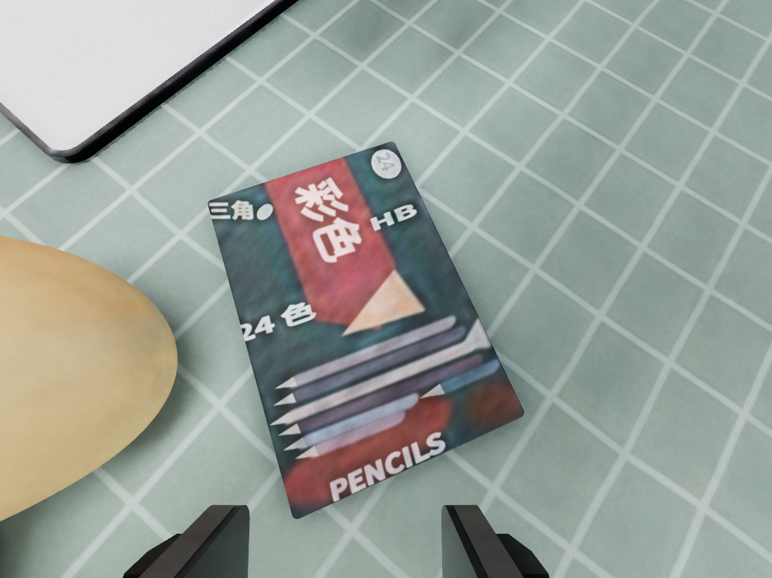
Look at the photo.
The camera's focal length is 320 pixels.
**Question:** What is the separation between the fingertips and the point at [168, 2] in cm? Leave out the unit.
**Answer:** 28.9

**Question:** What is the separation between the fingertips and the point at [381, 318] in cm? Leave out the unit.
**Answer:** 8.2

**Question:** What is the separation between the fingertips and the point at [406, 198] in cm? Leave out the unit.
**Answer:** 13.1

